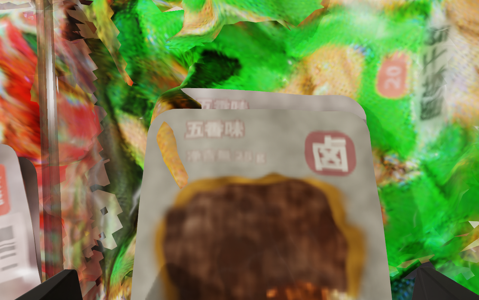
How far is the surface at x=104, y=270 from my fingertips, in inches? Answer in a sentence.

The separation between the fingertips and the surface at x=104, y=270 measures 4 in.

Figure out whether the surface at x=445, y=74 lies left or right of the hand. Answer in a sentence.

Horizontally, the surface at x=445, y=74 is offset from the gripper to the right.

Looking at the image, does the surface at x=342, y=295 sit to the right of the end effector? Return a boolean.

true

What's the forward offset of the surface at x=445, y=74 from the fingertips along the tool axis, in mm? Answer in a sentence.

Moving straight along its axis, the tool tip reaches the level of the surface at x=445, y=74 after 82 mm.

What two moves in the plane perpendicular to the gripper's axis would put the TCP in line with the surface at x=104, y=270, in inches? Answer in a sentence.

The in-plane displacement from the gripper axis to the surface at x=104, y=270 amounts to 2 in left and 2 in down.

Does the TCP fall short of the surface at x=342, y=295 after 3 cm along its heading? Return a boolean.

false

